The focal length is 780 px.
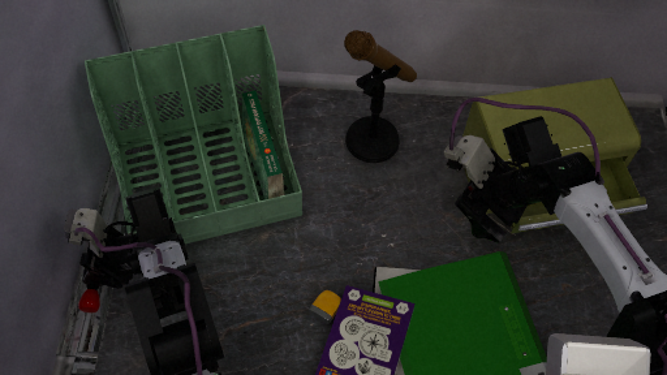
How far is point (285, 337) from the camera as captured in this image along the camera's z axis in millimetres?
1391

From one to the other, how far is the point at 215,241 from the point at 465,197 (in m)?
0.519

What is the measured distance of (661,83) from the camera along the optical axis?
167.7 centimetres

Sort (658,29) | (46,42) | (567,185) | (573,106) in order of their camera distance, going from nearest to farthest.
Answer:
1. (567,185)
2. (46,42)
3. (573,106)
4. (658,29)

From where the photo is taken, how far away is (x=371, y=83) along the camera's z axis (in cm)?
141.6

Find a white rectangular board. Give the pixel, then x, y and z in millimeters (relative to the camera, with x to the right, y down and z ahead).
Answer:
(388,274), at (104, 162, 1454)

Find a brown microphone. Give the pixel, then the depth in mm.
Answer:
(364, 43), 1295 mm

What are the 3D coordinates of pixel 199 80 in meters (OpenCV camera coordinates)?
(-0.255, -0.206, 1.485)

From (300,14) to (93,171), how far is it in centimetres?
51.3

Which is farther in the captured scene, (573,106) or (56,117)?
(573,106)

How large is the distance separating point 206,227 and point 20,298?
1.176 ft

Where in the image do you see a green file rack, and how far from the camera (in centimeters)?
(107, 83), 142.0 centimeters

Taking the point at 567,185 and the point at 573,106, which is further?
the point at 573,106

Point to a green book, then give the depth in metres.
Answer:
(262, 152), 1.433 metres

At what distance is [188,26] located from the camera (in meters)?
1.609

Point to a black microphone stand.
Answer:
(368,133)

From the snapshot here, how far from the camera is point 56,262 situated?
136.2 centimetres

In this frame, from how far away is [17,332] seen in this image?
48.06 inches

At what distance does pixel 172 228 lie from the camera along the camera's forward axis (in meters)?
1.266

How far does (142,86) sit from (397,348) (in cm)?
67.2

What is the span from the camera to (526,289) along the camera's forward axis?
57.16 inches

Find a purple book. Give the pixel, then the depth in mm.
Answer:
(381, 319), 1380 mm

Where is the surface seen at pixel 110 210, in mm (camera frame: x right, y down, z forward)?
(-451, 46, 1568)
